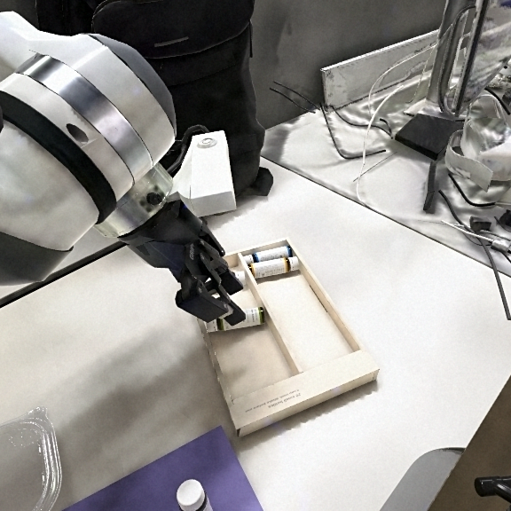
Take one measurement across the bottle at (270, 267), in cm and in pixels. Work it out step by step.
Real size ≈ 6.2 cm
Endpoints: (251, 271), (290, 264)
Size in the image = √((290 - 251)² + (271 - 264)²) = 40 px
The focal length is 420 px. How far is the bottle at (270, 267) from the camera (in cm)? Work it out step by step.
Distance from the camera = focal length × real size / size in the image = 420 × 6.2 / 40 = 65.1 cm
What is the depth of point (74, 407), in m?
0.488
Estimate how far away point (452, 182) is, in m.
0.900
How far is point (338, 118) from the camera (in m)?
1.144
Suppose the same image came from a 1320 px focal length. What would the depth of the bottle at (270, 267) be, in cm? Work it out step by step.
Distance from the camera = focal length × real size / size in the image = 1320 × 6.2 / 40 = 204.6 cm
